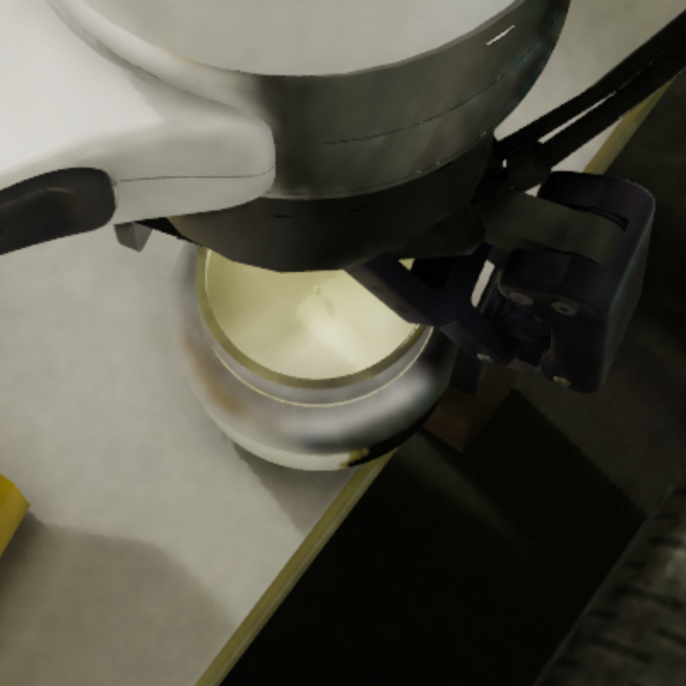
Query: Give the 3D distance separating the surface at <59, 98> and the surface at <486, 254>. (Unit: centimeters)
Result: 16
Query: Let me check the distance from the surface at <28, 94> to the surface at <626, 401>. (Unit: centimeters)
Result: 73
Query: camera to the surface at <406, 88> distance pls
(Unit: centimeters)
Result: 24
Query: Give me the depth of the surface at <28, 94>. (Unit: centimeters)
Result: 25
